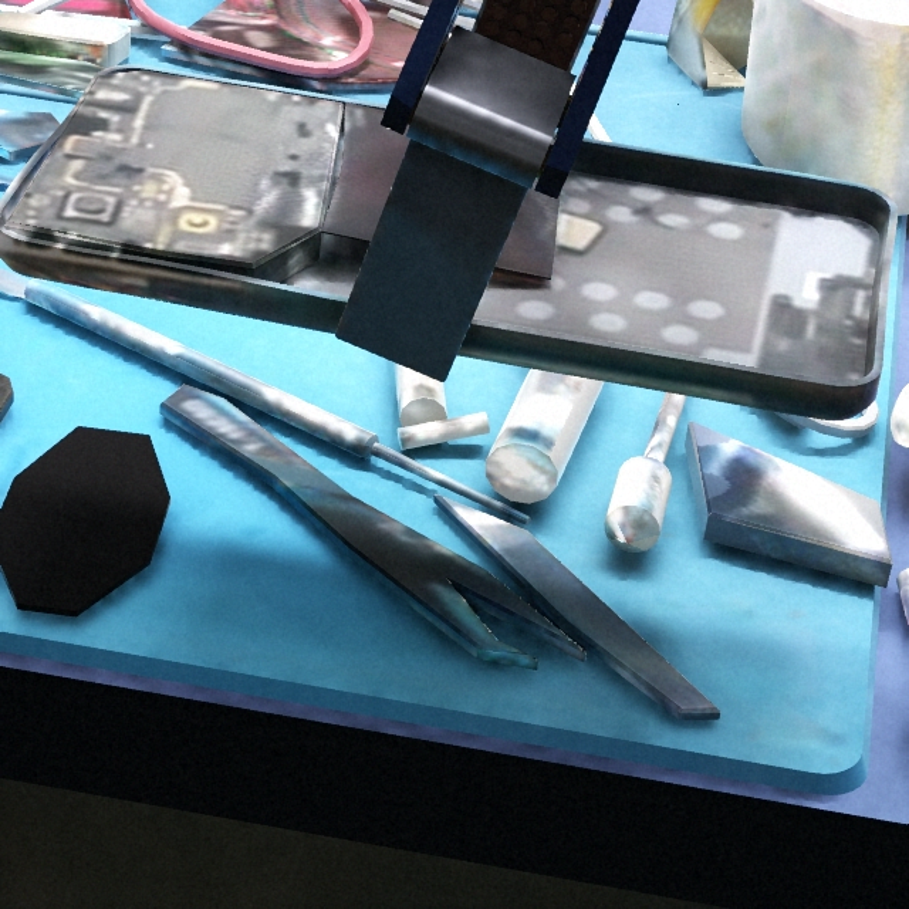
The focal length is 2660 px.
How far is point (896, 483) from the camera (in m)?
0.606
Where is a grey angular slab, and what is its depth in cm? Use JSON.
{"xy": [733, 483], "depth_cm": 57.7}
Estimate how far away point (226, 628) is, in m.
0.536
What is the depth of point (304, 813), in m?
0.537
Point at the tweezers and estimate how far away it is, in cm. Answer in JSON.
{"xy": [561, 605], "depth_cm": 54.5}
